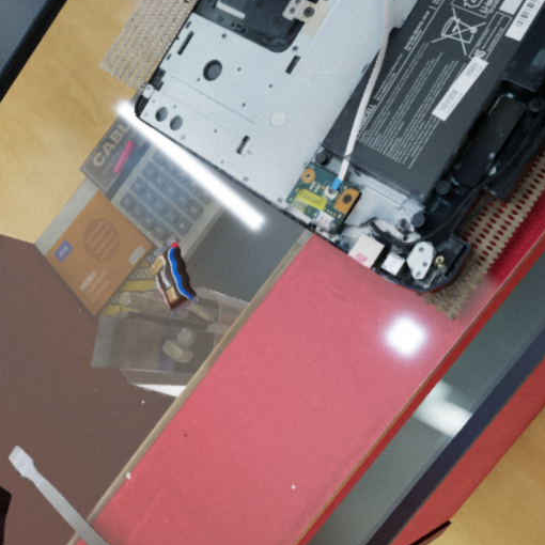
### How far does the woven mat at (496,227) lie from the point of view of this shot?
approx. 0.342m

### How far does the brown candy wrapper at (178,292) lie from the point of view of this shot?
approx. 0.412m

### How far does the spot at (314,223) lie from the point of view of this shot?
approx. 0.372m

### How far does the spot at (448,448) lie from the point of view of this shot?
approx. 0.684m

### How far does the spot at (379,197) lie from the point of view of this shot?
approx. 0.361m

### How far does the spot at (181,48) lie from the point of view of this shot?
approx. 0.451m

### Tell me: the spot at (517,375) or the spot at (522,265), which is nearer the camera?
the spot at (522,265)

